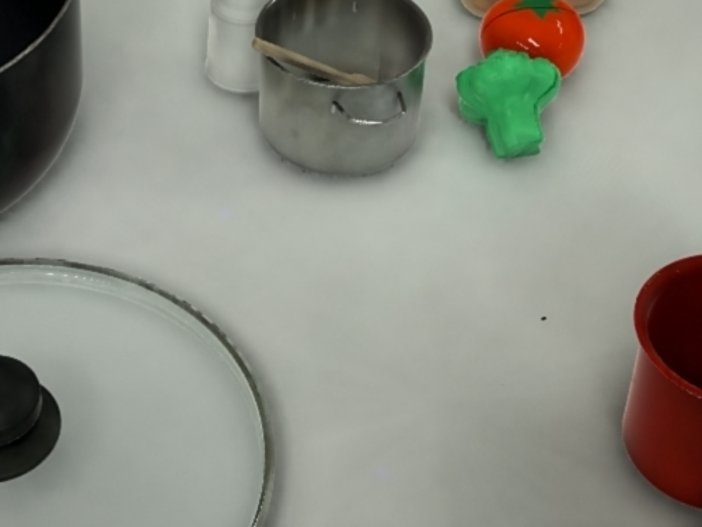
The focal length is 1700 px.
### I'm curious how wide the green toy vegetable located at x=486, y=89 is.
4.7 cm

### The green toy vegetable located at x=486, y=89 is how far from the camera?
92.6 cm

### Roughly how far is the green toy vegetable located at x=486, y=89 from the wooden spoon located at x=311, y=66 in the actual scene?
9.8 cm

